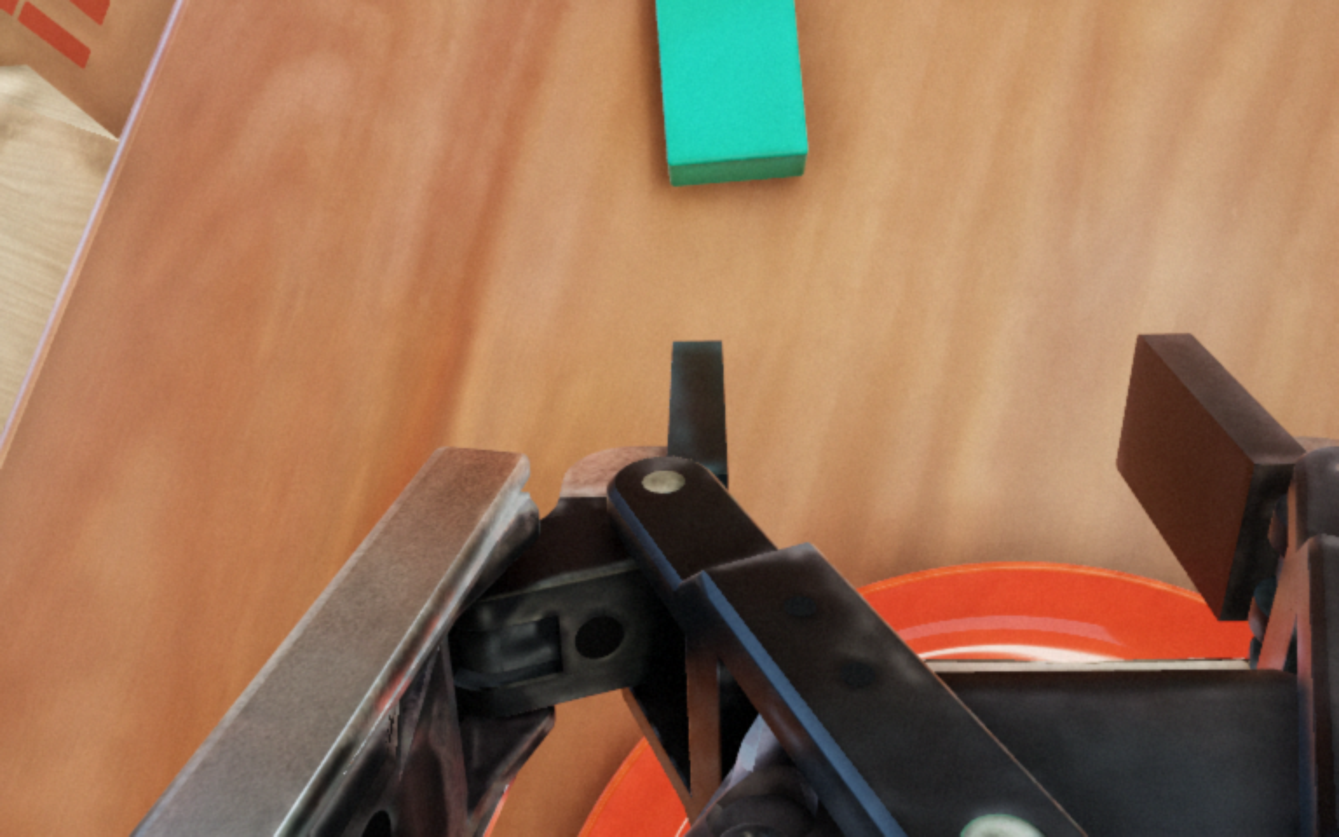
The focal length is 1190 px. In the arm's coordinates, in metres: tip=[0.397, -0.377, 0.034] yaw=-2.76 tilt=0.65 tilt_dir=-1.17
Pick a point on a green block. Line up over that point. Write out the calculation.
Green block: pixel (745, 117)
Where the gripper would land: (857, 459)
Offset right in the image ≈ -0.021 m
Offset up in the image ≈ 0.070 m
Image right, in the arm's axes = (cos(yaw), sin(yaw)) = (cos(-2.76), sin(-2.76)) = (-0.928, -0.372)
Image up, in the arm's axes = (-sin(yaw), cos(yaw)) = (0.372, -0.928)
Move = offset right × image right + offset up × image up = -0.021 × (-0.928, -0.372) + 0.070 × (0.372, -0.928) = (0.046, -0.057) m
New position = tip + move = (0.397, -0.377) + (0.046, -0.057) = (0.443, -0.434) m
Length of the move = √(0.046² + (-0.057)²) = 0.073 m
Lined up before the move (within 0.02 m)? 0.073 ≥ 0.02, so no
